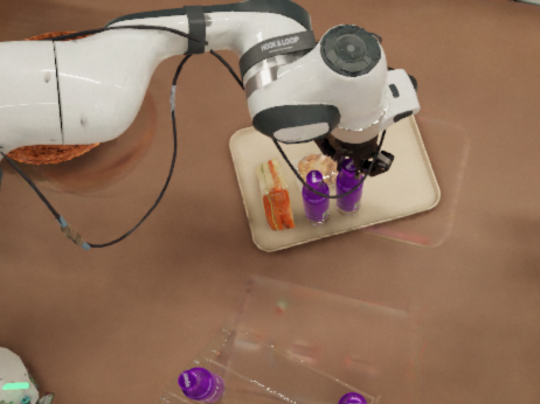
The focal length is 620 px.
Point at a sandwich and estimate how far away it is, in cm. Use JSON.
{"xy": [279, 190], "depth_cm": 112.6}
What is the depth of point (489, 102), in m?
1.301
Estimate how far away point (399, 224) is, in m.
1.225
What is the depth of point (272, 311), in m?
1.176
